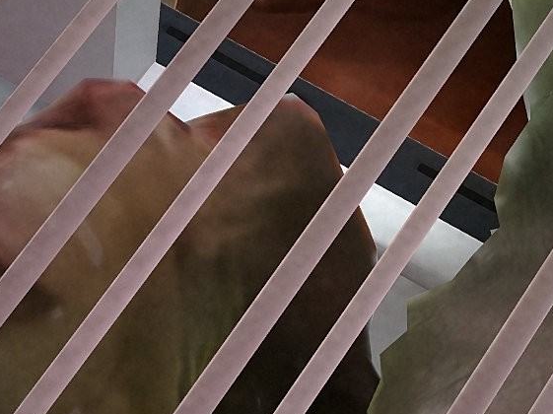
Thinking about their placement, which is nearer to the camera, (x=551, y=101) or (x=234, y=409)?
(x=551, y=101)

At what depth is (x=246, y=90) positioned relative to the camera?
929 millimetres

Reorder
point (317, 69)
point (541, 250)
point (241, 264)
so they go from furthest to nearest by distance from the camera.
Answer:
point (317, 69) > point (241, 264) > point (541, 250)

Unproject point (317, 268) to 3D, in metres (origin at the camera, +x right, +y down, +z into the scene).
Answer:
(0.012, 0.017, 0.709)

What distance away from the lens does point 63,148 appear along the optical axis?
0.666 metres

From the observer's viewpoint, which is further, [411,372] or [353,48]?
[353,48]

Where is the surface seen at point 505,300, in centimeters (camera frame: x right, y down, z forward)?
(5.7, 2.3, 62.8)

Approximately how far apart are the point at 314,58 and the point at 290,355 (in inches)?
25.21

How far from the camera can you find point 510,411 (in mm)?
605

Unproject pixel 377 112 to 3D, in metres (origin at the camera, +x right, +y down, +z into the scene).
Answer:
(0.053, -0.050, 1.329)

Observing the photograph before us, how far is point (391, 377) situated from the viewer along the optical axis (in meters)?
0.646

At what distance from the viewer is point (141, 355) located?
2.122ft

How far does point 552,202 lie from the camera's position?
62.0 cm

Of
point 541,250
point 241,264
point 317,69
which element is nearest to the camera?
point 541,250

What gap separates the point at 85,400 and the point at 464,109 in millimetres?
724

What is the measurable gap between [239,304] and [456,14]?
2.284 ft

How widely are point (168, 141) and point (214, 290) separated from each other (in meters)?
0.042

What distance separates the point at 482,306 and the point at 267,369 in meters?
0.096

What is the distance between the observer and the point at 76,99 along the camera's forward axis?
0.690 m

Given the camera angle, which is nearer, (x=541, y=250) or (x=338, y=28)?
(x=541, y=250)

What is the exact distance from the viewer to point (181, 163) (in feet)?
2.218

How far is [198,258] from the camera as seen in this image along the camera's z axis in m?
0.672
